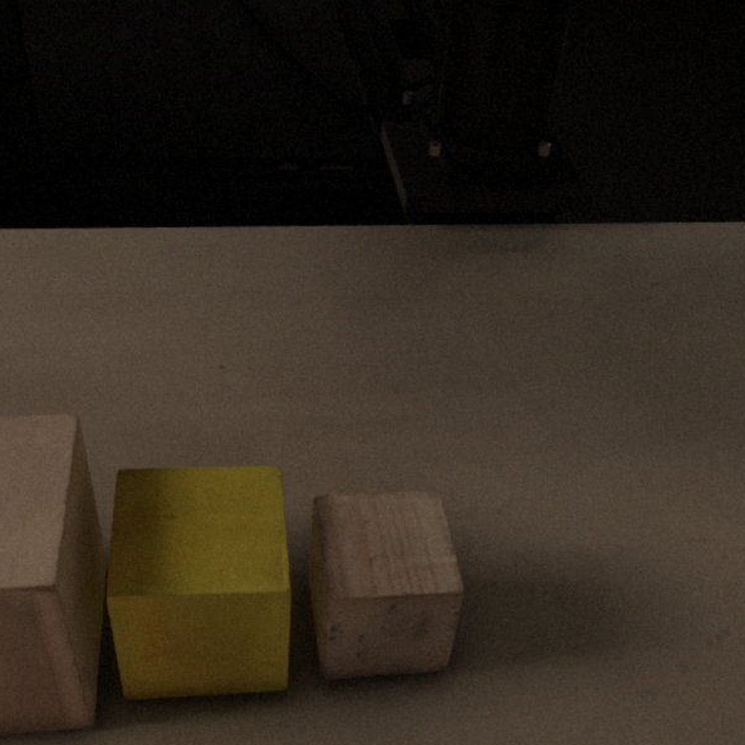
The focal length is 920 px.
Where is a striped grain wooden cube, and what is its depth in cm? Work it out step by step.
Position in the image: (375, 569)
Edge pixels: (379, 492), (392, 673)
Size in pixels = sqrt((392 - 379)**2 + (673 - 492)**2) = 181 px
Real size ~ 6.9 cm
Distance = focal length * real size / size in pixels = 920 * 6.9 / 181 = 35.1 cm
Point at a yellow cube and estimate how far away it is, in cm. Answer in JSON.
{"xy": [229, 608], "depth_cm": 30.9}
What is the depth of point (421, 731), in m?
0.339
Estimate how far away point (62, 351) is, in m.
0.487
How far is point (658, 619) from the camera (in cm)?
38.5
